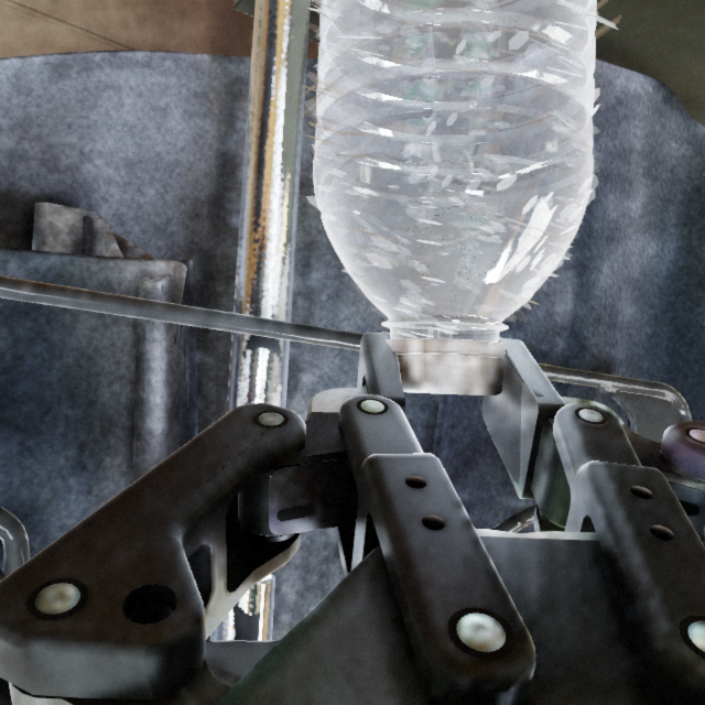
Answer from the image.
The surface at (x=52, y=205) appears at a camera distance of 321 millimeters.
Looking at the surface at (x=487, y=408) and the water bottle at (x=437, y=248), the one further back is the surface at (x=487, y=408).
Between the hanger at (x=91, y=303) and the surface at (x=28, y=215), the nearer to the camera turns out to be the hanger at (x=91, y=303).
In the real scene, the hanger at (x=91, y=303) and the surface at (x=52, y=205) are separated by 123 millimeters, point to point.
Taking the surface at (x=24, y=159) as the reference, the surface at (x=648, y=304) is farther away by 70 millimeters.
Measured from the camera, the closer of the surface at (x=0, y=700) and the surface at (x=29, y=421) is the surface at (x=0, y=700).
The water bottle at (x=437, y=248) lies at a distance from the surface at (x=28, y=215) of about 255 millimeters.
